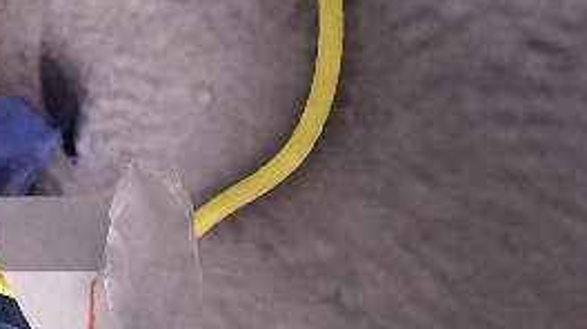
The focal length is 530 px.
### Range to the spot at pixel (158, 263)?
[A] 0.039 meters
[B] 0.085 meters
[B]

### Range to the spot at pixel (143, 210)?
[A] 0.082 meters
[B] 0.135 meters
[A]

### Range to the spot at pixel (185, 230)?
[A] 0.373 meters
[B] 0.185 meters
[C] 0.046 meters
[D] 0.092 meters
[D]

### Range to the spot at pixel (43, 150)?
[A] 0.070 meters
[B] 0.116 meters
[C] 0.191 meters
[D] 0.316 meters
[C]

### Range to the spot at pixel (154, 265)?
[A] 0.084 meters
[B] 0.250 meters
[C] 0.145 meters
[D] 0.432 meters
[A]

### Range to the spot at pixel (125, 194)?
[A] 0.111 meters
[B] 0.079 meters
[B]

